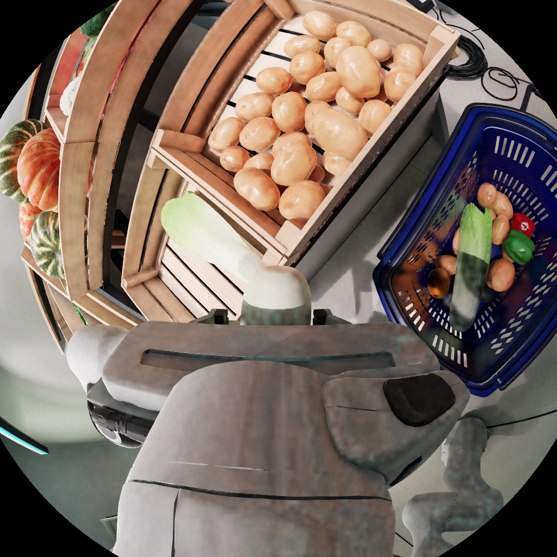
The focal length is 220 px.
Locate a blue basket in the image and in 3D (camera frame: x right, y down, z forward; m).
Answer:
(425,203), at (0.235, -0.120, 0.287)

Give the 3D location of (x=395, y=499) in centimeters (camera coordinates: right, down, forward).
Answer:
(54.0, 102.3, 54.5)

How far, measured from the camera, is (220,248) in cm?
42.5

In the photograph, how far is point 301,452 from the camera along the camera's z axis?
0.124ft

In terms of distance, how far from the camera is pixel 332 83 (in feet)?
0.812

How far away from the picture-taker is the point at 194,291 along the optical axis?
2.035 feet

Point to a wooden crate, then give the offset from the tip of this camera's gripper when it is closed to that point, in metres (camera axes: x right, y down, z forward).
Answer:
[97, 117], offset (-0.301, -0.310, 0.012)

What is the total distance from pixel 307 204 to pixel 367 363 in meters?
0.228

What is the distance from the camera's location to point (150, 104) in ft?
1.741

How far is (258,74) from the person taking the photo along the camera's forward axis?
0.278m

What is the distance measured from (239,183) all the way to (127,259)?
1.421ft

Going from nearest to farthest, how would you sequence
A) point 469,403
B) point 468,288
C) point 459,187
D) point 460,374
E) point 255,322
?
1. point 255,322
2. point 460,374
3. point 459,187
4. point 468,288
5. point 469,403

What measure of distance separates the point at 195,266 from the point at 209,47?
1.776 ft

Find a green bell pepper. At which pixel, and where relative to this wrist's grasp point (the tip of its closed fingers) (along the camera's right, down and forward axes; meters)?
[514,250], offset (0.534, -0.097, 0.086)

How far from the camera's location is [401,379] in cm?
6.8

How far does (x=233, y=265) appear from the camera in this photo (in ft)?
1.408

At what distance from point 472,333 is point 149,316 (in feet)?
2.869

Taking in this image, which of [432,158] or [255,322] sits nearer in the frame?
[255,322]

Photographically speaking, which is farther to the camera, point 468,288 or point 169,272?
point 169,272

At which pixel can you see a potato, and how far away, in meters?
(291,161), 0.281 meters

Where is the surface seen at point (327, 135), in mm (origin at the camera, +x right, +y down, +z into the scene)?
(64, -184, 240)
